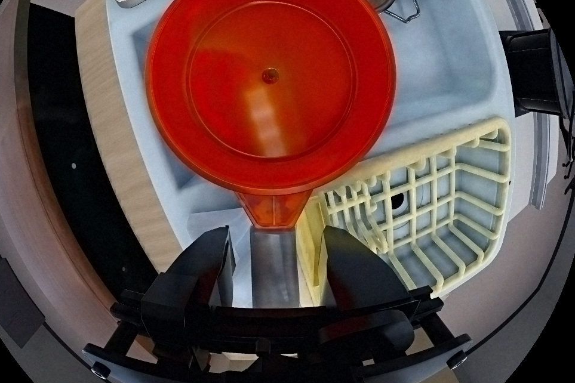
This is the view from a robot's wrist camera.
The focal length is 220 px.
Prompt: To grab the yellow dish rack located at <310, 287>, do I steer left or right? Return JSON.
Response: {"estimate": "right"}

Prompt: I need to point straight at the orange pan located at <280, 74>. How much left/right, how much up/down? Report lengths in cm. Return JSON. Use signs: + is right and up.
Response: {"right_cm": 0.1, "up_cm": 7.6}

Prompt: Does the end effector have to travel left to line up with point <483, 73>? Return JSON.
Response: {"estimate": false}

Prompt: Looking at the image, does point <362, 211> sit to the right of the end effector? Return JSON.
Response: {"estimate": true}

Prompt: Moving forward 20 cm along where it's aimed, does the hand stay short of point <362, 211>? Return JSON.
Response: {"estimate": false}

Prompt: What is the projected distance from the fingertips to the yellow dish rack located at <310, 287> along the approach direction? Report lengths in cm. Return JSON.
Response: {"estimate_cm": 1.7}

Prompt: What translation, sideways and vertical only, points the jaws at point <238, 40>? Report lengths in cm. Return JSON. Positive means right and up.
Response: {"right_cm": -1.8, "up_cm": 9.3}

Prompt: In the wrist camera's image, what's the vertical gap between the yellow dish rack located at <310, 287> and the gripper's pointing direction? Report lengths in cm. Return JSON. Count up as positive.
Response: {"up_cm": -3.8}

